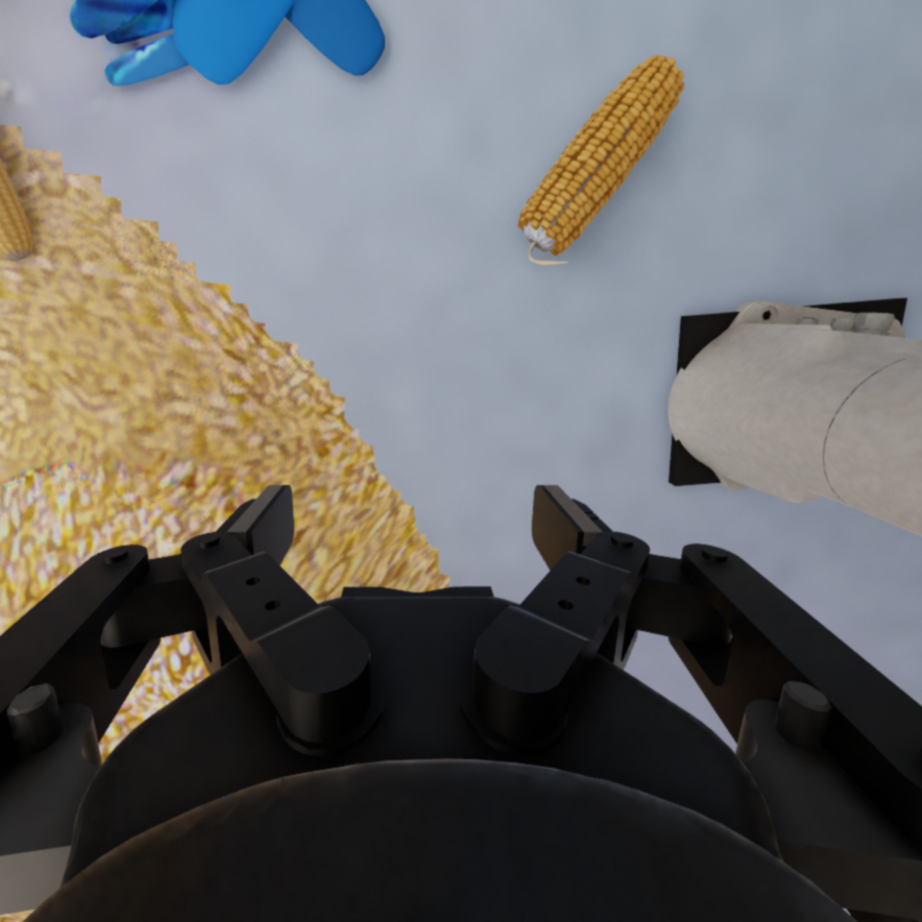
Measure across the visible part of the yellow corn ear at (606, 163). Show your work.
Actual span ≈ 5.3 cm
Edges: (572, 139), (626, 177)
Span in the image = √((626 - 572)² + (177 - 139)²) = 66 px
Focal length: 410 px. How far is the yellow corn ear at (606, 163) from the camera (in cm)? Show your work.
Distance from the camera = focal length × actual span / span in the image = 410 × 5.3 / 66 = 32.9 cm
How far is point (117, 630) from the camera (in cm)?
9.2
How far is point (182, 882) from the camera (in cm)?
2.1
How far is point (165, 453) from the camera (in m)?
0.343
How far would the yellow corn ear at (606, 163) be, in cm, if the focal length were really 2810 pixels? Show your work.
Distance from the camera = focal length × actual span / span in the image = 2810 × 5.3 / 66 = 225.7 cm
